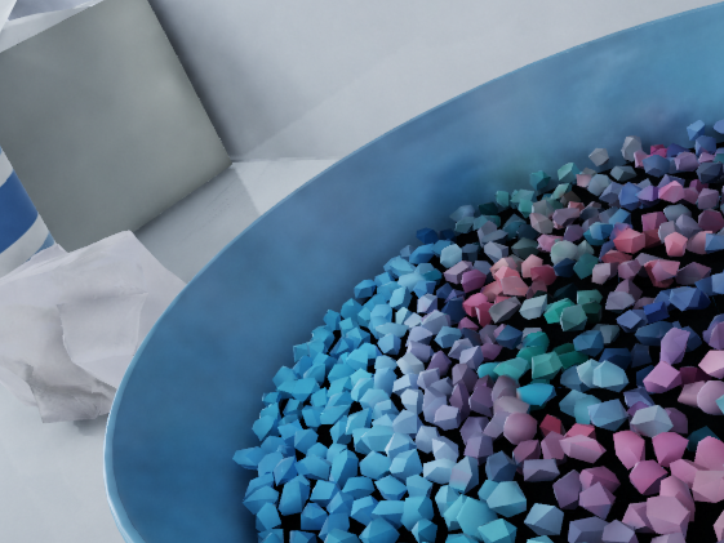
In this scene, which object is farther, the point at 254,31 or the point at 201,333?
the point at 254,31

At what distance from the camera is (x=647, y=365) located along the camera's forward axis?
0.503 feet

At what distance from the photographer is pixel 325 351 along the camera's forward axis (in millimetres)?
197

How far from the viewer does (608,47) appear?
0.726 ft

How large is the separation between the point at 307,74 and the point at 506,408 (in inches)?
12.38

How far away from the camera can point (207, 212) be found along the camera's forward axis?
47.8 centimetres

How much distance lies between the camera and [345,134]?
44.8 centimetres

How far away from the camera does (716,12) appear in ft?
0.682

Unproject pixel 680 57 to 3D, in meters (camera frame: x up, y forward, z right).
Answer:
(0.049, 0.214, 0.073)

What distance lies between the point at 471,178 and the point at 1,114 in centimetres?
30.4

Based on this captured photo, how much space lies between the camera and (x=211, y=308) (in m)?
0.196

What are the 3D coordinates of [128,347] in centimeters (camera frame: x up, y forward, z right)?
(-2.3, 28.4, -7.1)

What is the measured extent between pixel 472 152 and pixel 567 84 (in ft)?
0.091

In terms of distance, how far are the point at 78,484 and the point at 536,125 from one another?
0.176 metres

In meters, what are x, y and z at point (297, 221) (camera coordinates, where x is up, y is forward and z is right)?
(0.012, 0.217, -0.015)

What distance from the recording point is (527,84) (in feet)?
0.748

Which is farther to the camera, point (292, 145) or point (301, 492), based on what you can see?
point (292, 145)

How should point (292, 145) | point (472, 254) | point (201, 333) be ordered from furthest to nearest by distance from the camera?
point (292, 145)
point (472, 254)
point (201, 333)

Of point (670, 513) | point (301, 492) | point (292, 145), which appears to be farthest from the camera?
point (292, 145)

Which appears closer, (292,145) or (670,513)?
(670,513)

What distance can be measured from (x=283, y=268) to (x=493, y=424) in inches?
3.05

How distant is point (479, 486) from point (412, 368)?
0.036m

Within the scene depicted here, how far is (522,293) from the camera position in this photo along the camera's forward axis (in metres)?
0.182
